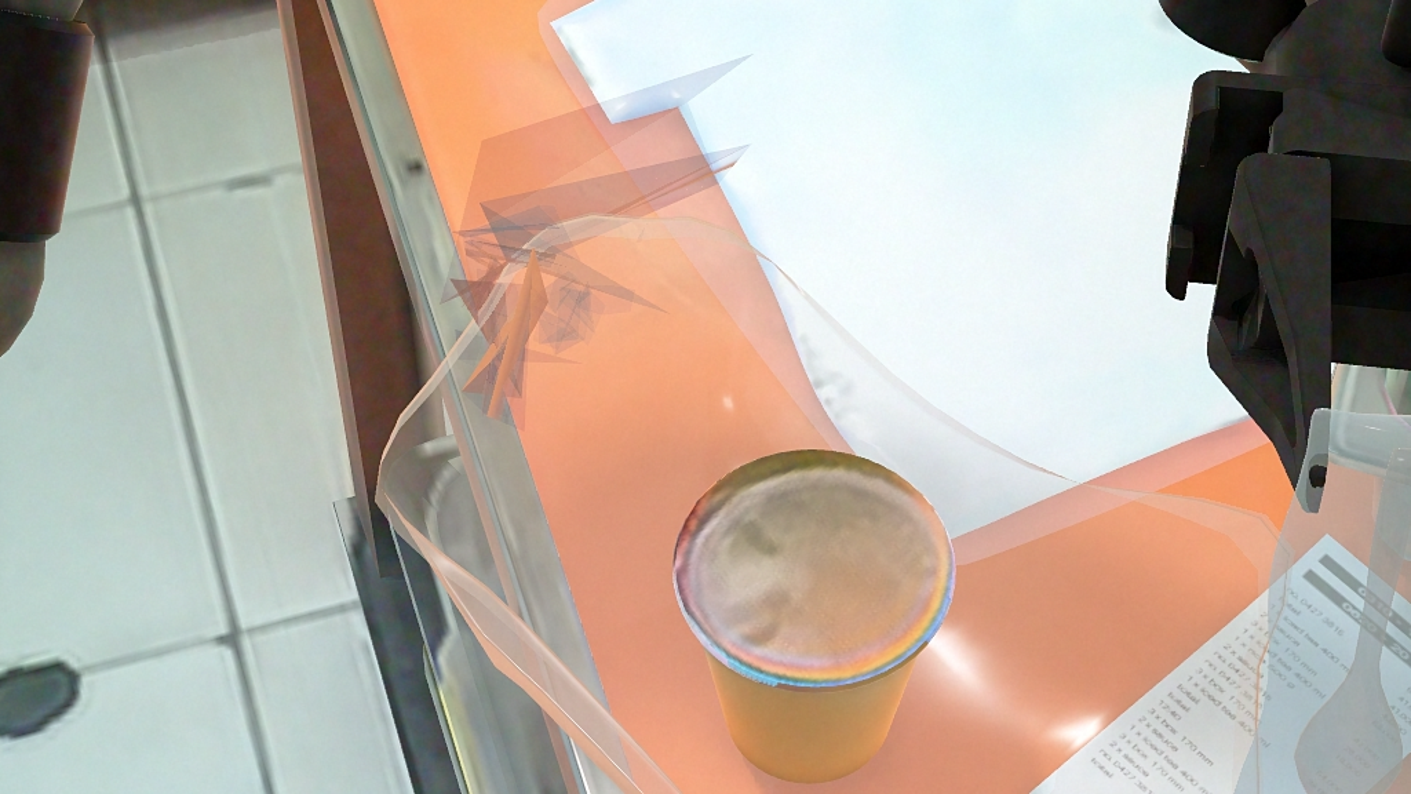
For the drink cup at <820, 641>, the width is 8.9 centimetres.
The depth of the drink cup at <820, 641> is 101.0 centimetres.
